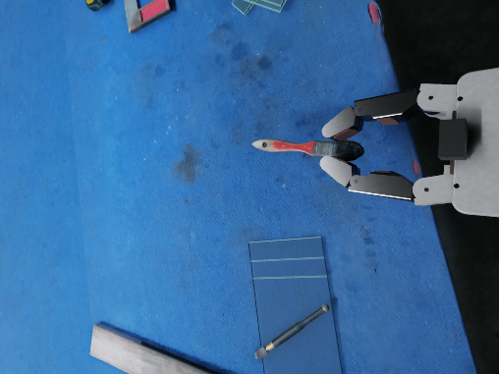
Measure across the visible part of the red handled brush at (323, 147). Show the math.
True span: about 17.1 cm
Endpoints: (259, 140), (364, 152)
Span in the image = sqrt((364 - 259)^2 + (152 - 140)^2) = 106 px
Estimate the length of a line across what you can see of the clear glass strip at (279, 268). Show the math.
True span: about 13.9 cm
Endpoints: (251, 270), (326, 266)
Span in the image = sqrt((326 - 251)^2 + (270 - 266)^2) = 75 px
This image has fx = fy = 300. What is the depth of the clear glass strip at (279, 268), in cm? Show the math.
Depth = focal length * true span / span in the image = 300 * 13.9 / 75 = 55.6 cm
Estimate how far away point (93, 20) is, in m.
0.79
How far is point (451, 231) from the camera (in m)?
1.09
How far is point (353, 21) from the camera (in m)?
0.54
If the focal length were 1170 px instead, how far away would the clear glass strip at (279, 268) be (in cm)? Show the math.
Depth = focal length * true span / span in the image = 1170 * 13.9 / 75 = 216.8 cm
